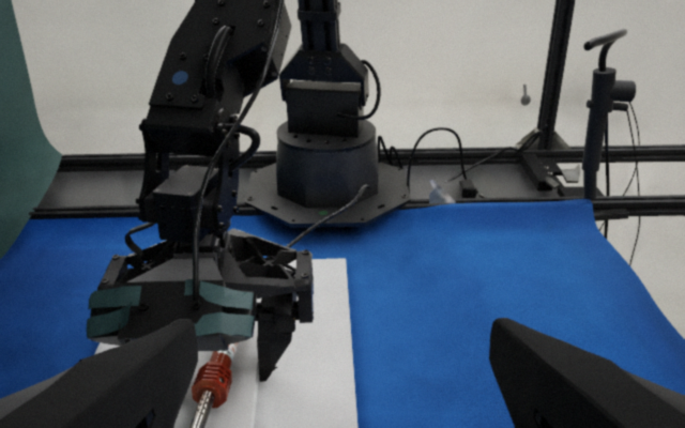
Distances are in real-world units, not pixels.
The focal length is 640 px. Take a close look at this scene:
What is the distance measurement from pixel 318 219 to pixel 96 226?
0.878 ft

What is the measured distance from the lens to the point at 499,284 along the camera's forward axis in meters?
0.67

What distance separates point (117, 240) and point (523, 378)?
693 mm

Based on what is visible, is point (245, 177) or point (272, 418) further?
point (245, 177)

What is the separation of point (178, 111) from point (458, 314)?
35.0 cm

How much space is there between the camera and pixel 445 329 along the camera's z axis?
0.60 meters

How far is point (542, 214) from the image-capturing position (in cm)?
77.7

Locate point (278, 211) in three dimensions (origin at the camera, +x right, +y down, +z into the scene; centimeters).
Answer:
(-7.6, -0.3, 76.1)

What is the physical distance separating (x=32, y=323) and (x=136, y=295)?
0.32 meters

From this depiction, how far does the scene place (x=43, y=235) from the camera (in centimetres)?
75.5

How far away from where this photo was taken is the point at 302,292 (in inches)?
17.88

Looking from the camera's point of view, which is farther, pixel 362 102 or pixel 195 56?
pixel 362 102

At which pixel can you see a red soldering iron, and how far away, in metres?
(208, 380), 0.457 metres

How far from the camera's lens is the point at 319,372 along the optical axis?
525 mm

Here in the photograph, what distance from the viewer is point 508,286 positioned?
665 millimetres

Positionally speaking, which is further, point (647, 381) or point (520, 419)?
point (520, 419)

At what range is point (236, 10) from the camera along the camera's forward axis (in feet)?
1.39

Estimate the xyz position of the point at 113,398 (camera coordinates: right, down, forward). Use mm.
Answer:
(-37, 30, 103)
